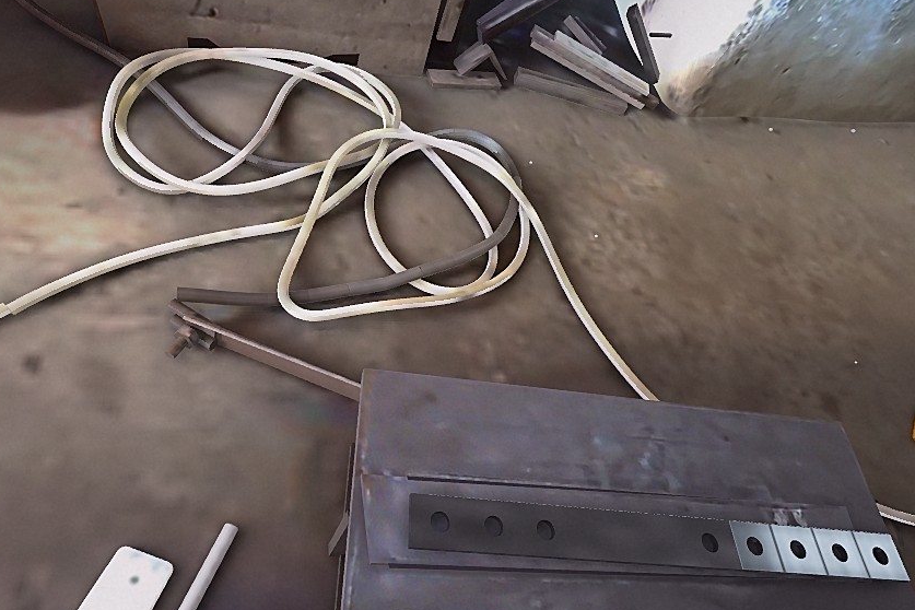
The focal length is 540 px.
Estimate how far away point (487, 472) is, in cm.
34.1
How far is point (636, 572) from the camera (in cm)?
32.4
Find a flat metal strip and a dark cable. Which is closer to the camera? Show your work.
Flat metal strip: at (465, 519), depth ≈ 31.2 cm
Dark cable: at (429, 267), depth ≈ 52.3 cm
Depths: 31.2 < 52.3
Closer to the camera: flat metal strip
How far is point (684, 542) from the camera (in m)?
0.335
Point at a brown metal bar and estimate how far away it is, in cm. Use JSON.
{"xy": [190, 331], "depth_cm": 43.8}
